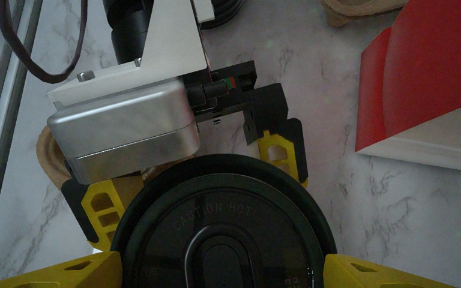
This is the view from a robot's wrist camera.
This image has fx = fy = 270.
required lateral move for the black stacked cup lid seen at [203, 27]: left
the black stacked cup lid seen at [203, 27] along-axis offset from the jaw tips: 23cm
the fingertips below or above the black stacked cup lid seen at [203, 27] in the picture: below
